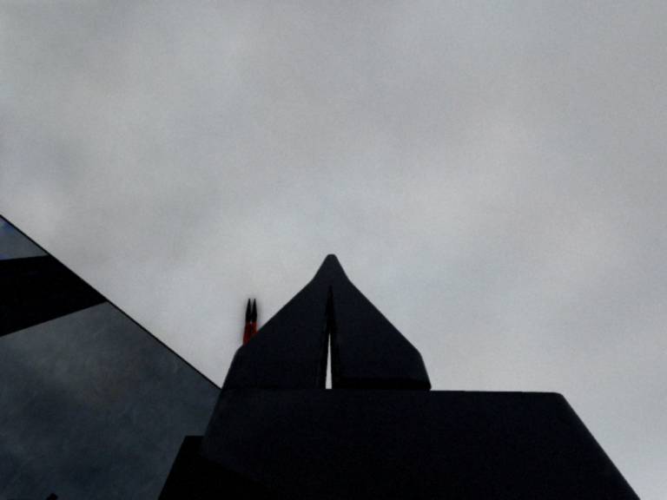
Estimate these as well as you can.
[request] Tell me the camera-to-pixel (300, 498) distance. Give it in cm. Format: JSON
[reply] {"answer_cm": 3.2}
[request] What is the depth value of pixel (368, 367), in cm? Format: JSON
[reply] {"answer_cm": 4.2}
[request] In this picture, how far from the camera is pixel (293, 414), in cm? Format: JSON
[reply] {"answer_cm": 3.7}
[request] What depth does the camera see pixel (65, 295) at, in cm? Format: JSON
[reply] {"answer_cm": 42.9}
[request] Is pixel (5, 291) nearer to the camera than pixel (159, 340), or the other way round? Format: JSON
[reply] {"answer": "pixel (159, 340)"}
